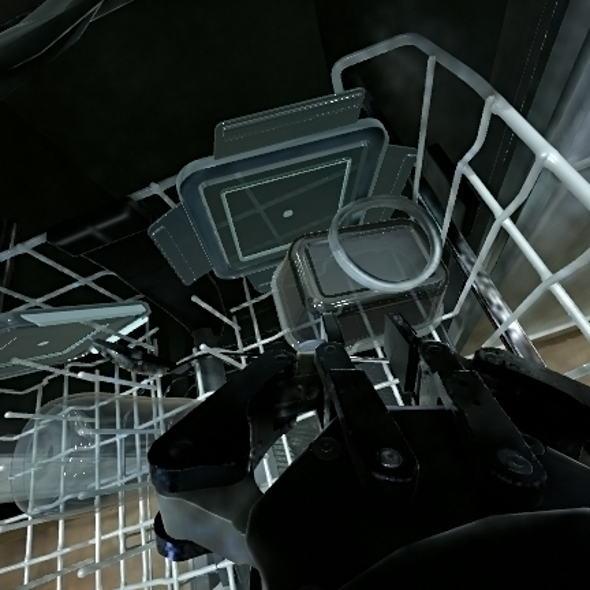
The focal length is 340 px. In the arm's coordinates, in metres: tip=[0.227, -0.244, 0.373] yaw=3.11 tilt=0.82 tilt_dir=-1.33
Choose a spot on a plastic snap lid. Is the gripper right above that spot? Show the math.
Plastic snap lid: pixel (261, 216)
Spot straight below the gripper: (388, 410)
Gap right in the picture ≈ -0.071 m
Gap up in the picture ≈ 0.115 m
Picture right, in the arm's axes = (cos(yaw), sin(yaw)) = (cos(3.11), sin(3.11)) = (-1.000, 0.032)
Picture up, in the arm's axes = (-sin(yaw), cos(yaw)) = (-0.032, -1.000)
Move = gap right × picture right + gap up × picture up = -0.071 × (-1.000, 0.032) + 0.115 × (-0.032, -1.000) = (0.067, -0.117) m
Target = tip + move = (0.227, -0.244) + (0.067, -0.117) = (0.294, -0.361) m
Length of the move = √(0.067² + (-0.117)²) = 0.135 m
Lined up (within 0.02 m)? 0.135 ≥ 0.02, so no
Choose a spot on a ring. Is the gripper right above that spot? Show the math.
Ring: pixel (418, 216)
Spot straight below the gripper: (388, 410)
Gap right in the picture ≈ 0.051 m
Gap up in the picture ≈ 0.122 m
Picture right, in the arm's axes = (cos(yaw), sin(yaw)) = (cos(3.11), sin(3.11)) = (-1.000, 0.032)
Picture up, in the arm's axes = (-sin(yaw), cos(yaw)) = (-0.032, -1.000)
Move = gap right × picture right + gap up × picture up = 0.051 × (-1.000, 0.032) + 0.122 × (-0.032, -1.000) = (-0.055, -0.120) m
Target = tip + move = (0.227, -0.244) + (-0.055, -0.120) = (0.172, -0.364) m
Length of the move = √((-0.055)² + (-0.120)²) = 0.132 m
Lined up (within 0.02 m)? 0.132 ≥ 0.02, so no
